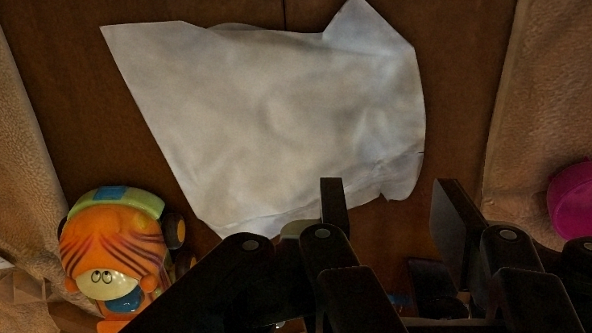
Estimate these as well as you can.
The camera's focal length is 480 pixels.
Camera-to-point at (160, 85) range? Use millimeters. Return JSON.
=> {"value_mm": 331}
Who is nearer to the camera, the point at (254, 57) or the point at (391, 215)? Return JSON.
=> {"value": "point at (254, 57)"}
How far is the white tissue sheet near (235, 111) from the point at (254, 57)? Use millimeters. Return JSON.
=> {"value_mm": 43}
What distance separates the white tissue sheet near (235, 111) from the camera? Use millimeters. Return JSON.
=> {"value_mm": 337}
